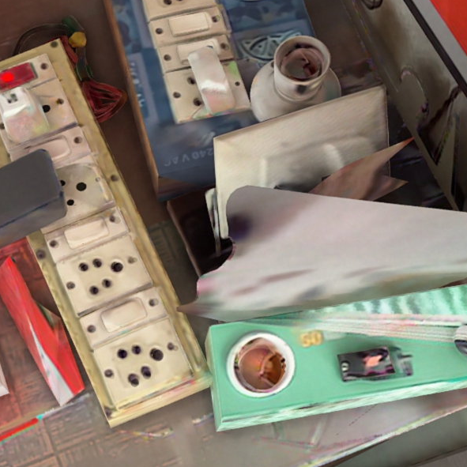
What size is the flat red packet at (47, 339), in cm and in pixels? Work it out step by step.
Real size ≈ 11.3 cm
Opposite edges: (5, 260), (76, 394)
Size in the image = √((76 − 5)² + (394 − 260)²) = 152 px
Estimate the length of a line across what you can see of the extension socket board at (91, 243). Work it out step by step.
Real size ≈ 29.3 cm
Opposite edges: (9, 58), (163, 405)
Size in the image = √((163 − 9)² + (405 − 58)²) = 380 px
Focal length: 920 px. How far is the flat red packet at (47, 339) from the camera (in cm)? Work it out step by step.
Depth = focal length × real size ÷ size in the image = 920 × 11.3 ÷ 152 = 68.4 cm
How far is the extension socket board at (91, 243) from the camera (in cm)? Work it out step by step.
Depth = focal length × real size ÷ size in the image = 920 × 29.3 ÷ 380 = 70.9 cm
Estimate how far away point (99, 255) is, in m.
0.670
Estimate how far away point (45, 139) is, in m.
0.705
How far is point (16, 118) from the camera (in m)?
0.675
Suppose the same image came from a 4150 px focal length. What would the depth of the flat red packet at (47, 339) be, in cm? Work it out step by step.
Depth = focal length × real size ÷ size in the image = 4150 × 11.3 ÷ 152 = 308.5 cm
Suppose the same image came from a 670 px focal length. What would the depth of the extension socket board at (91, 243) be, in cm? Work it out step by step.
Depth = focal length × real size ÷ size in the image = 670 × 29.3 ÷ 380 = 51.7 cm
